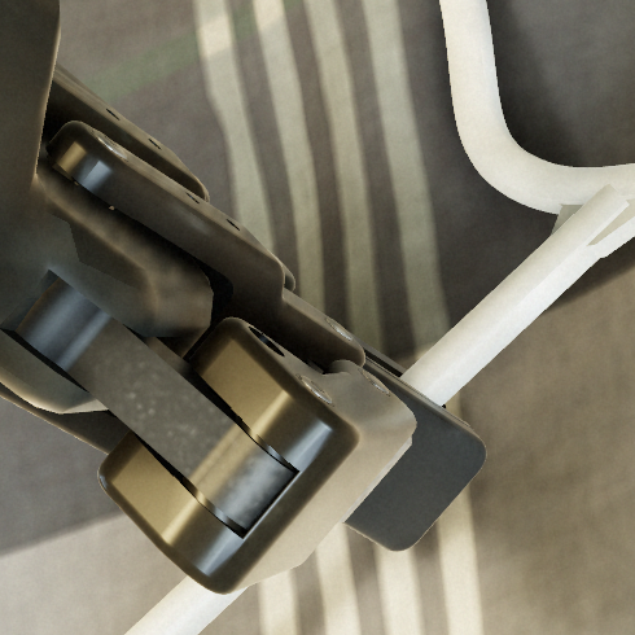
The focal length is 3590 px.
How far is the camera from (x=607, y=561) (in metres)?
0.517

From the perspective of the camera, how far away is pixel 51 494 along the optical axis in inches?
23.24

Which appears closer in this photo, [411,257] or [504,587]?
[504,587]

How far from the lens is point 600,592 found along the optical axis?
51.5 centimetres

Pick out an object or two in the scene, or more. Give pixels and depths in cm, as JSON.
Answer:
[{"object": "white clothes hanger", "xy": [561, 259], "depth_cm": 52.7}]

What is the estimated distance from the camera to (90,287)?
430 millimetres

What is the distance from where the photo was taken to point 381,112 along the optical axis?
1.903 feet

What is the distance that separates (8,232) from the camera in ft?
1.388

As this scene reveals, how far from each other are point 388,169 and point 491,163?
3.3 centimetres

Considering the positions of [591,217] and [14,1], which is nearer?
[14,1]

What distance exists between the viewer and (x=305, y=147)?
23.23 inches

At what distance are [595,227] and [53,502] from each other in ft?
0.373

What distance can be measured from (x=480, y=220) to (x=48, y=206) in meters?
0.149

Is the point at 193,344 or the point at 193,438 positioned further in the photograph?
the point at 193,344

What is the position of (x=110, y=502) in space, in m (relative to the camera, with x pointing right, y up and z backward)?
(-0.034, -0.030, -0.586)

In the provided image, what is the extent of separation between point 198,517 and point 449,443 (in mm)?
98

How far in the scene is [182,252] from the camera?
47.2 centimetres

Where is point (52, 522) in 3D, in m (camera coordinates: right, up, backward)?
(-0.043, -0.034, -0.588)
